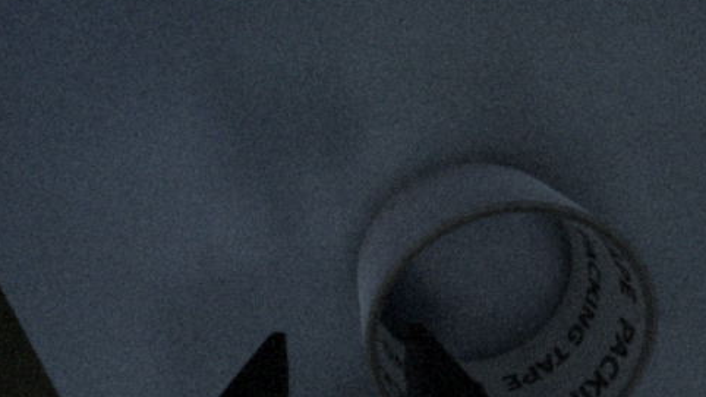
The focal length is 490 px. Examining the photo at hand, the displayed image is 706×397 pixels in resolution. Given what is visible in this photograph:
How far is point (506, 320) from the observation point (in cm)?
19.0

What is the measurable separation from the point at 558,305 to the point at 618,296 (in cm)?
3.9

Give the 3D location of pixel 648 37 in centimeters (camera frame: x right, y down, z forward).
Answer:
(9.6, -5.3, 16.3)

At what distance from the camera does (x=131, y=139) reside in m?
0.167

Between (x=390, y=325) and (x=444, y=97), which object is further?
(x=390, y=325)

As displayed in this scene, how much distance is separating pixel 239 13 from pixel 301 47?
0.072ft

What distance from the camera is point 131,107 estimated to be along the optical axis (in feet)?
0.538

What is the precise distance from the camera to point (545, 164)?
0.570 ft

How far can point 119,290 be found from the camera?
18.2 centimetres

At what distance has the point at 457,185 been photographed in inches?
5.90

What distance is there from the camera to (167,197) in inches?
6.80

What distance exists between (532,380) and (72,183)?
0.575 feet

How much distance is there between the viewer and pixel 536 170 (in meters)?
0.174

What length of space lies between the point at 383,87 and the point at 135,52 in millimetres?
81

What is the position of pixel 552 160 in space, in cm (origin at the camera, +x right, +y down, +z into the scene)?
(7.0, -1.3, 17.3)

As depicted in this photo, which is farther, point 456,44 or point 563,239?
point 563,239

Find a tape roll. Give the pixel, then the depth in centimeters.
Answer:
(538, 374), 17.5 centimeters
